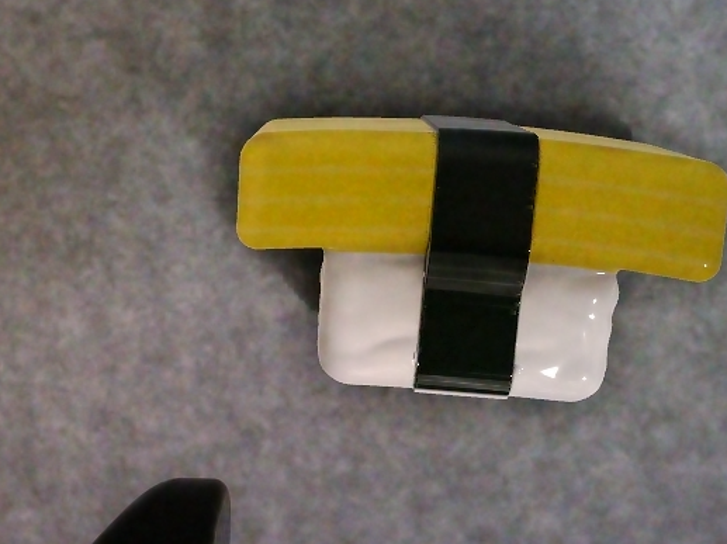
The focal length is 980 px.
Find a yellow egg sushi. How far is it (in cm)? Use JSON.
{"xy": [475, 257], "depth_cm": 8.3}
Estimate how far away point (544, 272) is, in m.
0.086
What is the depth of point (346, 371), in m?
0.088
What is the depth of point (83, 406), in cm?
10.8
